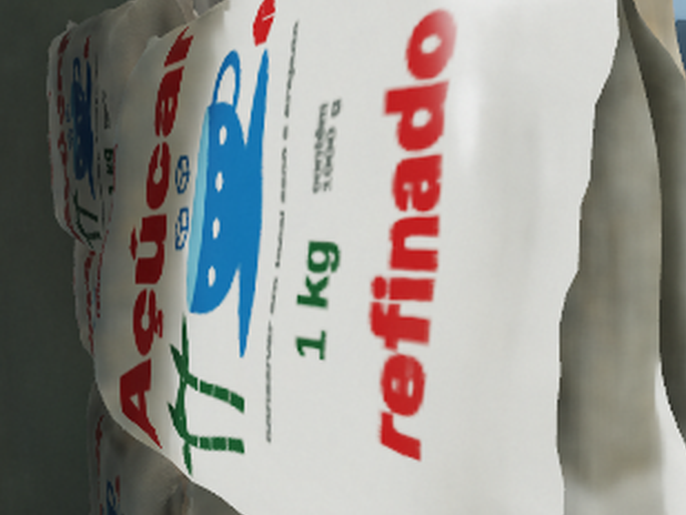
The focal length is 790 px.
pixel (511, 7) depth value (centimeters) = 13
pixel (671, 69) z distance from camera (centimeters) = 14
the white sugar bag at pixel (420, 205) compared to pixel (247, 69), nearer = white sugar bag at pixel (420, 205)
